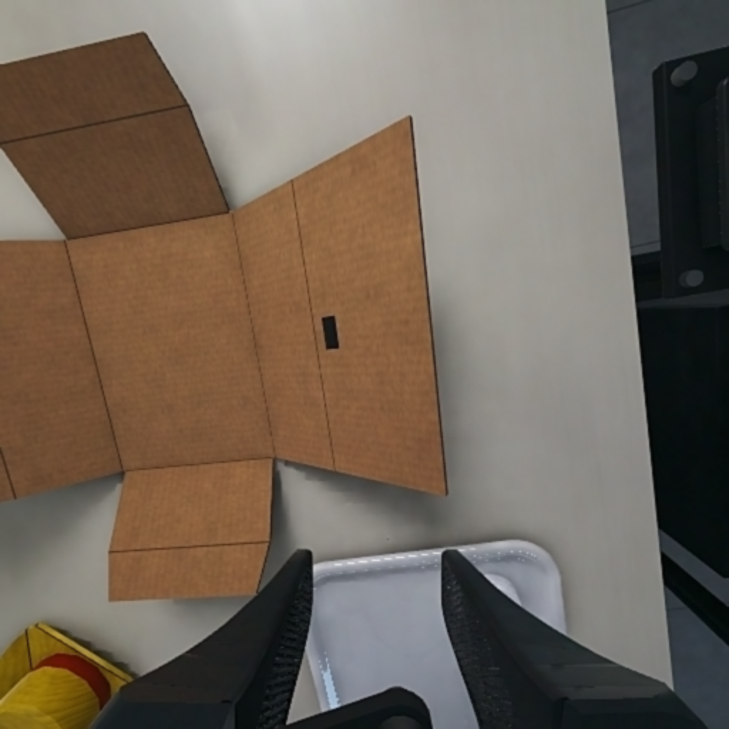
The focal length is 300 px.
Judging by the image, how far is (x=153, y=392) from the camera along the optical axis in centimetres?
22.7

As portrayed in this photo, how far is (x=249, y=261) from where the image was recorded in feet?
0.663

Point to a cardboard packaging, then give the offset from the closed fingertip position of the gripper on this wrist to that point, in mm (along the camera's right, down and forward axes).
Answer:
(98,382), offset (-204, -67, 114)

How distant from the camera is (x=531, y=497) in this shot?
8.68 inches

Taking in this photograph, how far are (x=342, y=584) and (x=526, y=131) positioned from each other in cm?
34.1

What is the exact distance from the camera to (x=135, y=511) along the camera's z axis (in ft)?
0.739

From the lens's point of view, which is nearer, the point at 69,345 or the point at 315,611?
the point at 69,345

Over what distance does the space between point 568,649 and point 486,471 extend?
165mm

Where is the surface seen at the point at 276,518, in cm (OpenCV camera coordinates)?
(-6.9, 12.1, 23.8)

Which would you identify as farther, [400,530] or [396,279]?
[400,530]

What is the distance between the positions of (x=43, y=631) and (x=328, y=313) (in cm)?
38.4

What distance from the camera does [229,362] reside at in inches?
8.61

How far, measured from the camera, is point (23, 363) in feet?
0.688

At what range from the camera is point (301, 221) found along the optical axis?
17.1cm

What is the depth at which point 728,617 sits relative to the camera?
442 millimetres

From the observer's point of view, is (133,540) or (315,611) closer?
(133,540)

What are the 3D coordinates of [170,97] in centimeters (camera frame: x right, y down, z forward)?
(-10.7, -14.7, 16.7)

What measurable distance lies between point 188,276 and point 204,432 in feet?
0.371
